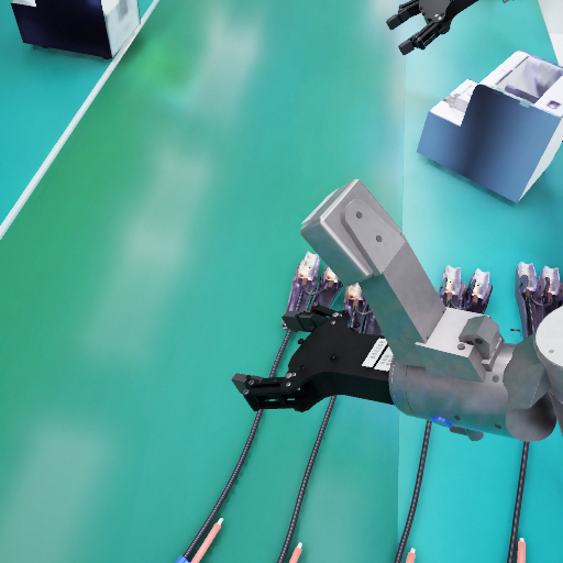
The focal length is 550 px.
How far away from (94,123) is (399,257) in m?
0.712

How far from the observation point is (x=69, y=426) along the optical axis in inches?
22.24

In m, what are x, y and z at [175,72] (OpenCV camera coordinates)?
(-0.191, -0.377, 0.991)

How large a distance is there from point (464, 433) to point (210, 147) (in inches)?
24.30

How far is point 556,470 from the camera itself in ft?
1.835

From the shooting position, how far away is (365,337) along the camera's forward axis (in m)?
0.421

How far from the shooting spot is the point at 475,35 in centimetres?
113.0

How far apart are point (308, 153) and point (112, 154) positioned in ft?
0.986

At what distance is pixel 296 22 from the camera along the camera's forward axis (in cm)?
113.2

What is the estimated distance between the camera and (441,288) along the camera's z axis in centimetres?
67.9

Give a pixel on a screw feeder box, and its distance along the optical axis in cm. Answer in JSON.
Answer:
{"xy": [495, 150], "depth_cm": 76.4}

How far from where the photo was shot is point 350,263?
31.1 cm

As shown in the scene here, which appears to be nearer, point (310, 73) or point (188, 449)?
point (188, 449)

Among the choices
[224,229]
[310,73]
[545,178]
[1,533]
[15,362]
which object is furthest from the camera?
[310,73]

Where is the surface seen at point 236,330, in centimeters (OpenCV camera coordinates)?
(-5.2, 5.8, 65.0)

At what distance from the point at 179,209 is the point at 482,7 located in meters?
0.890

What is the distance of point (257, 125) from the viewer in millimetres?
903

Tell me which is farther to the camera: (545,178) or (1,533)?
(545,178)
